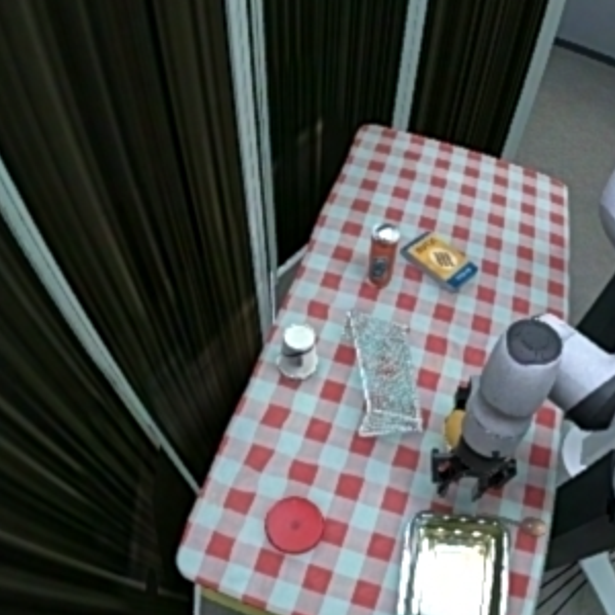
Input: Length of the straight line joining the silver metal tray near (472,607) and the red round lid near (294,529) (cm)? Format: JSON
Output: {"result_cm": 32.3}
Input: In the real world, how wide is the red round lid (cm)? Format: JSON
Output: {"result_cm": 9.5}
